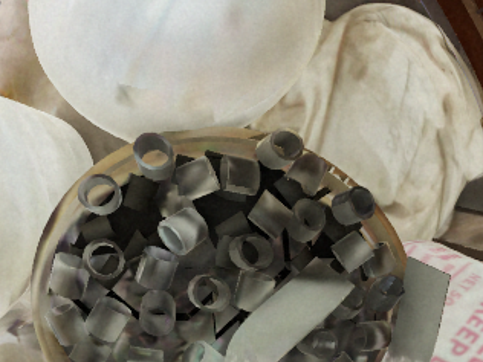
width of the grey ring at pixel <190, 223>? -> 3.2 cm
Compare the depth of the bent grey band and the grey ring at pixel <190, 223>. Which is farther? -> the grey ring
